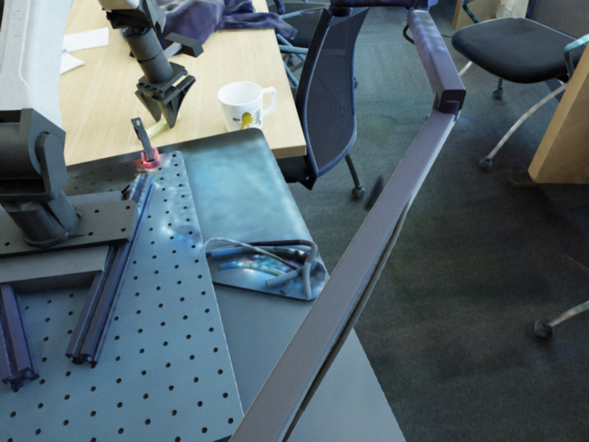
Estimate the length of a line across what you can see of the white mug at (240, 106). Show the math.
True size ≈ 12.7 cm
Opposite edges: (220, 108), (276, 103)
Size in pixels = √((276 - 220)² + (108 - 103)²) = 56 px
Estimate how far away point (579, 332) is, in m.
1.355
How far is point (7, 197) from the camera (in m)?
0.465
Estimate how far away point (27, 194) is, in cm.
46.4
